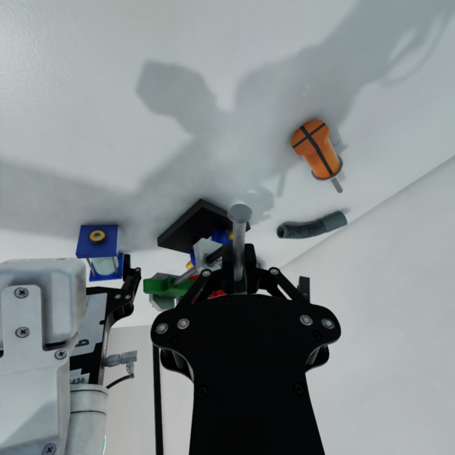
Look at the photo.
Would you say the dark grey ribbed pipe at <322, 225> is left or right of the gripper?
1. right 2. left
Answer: 1
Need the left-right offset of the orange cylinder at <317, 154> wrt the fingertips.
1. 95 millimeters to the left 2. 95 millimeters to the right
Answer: 2
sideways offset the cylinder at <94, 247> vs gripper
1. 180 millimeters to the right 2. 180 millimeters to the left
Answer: 2
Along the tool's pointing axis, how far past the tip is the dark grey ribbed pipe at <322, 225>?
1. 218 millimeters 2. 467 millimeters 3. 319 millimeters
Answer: 1
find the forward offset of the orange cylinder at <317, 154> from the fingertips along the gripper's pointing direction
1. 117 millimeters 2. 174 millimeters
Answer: 1
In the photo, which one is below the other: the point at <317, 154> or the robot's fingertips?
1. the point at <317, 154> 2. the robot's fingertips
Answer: 2
